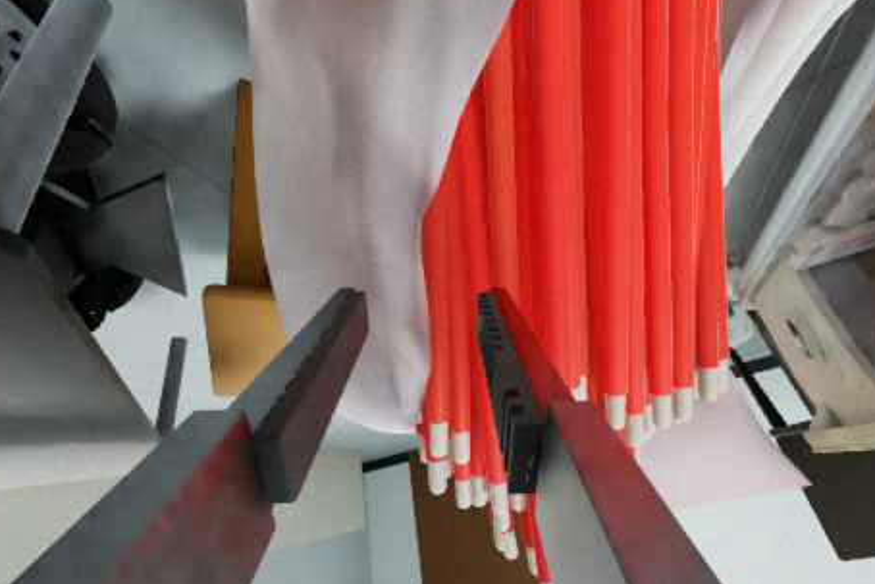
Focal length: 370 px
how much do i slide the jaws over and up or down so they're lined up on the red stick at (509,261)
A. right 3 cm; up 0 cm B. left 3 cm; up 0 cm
A

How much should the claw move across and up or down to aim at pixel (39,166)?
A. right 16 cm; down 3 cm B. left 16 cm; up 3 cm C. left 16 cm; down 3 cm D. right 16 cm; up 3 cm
B

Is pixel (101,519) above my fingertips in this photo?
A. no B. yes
A

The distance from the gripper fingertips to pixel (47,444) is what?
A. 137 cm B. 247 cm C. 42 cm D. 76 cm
C

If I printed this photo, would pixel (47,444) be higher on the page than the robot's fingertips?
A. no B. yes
A

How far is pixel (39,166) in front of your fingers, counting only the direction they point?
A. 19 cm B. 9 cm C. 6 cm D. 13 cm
B

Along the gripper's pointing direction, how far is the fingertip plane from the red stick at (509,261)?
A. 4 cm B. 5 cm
A

